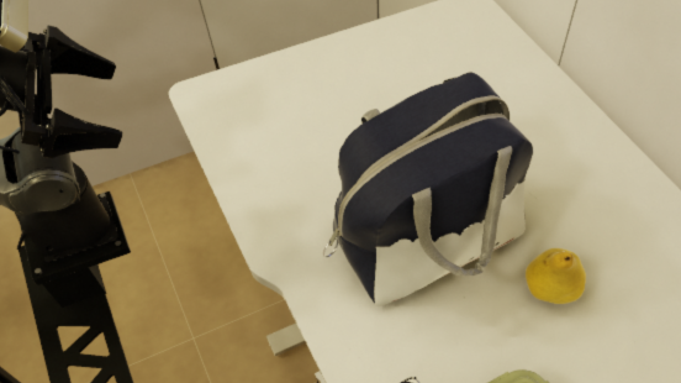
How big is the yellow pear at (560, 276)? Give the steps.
True size ≈ 7.2 cm
Endpoints: (525, 276), (585, 276)
Apparent size = 585 - 525 = 60 px
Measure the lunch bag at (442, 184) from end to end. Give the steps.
True size ≈ 24.3 cm
Endpoints: (333, 228), (532, 149)
Apparent size = √((532 - 333)² + (228 - 149)²) = 214 px
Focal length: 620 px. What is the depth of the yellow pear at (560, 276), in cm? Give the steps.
Distance from the camera = focal length × true size / apparent size = 620 × 7.2 / 60 = 74.4 cm
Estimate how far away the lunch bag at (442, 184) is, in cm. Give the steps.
Distance from the camera = focal length × true size / apparent size = 620 × 24.3 / 214 = 70.4 cm
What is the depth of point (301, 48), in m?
1.068
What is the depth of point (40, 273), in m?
0.812
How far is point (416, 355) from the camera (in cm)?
76.1
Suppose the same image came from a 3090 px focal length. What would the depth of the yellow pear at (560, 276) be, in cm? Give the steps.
Distance from the camera = focal length × true size / apparent size = 3090 × 7.2 / 60 = 370.8 cm
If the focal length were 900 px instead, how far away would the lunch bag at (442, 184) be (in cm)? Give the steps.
Distance from the camera = focal length × true size / apparent size = 900 × 24.3 / 214 = 102.2 cm
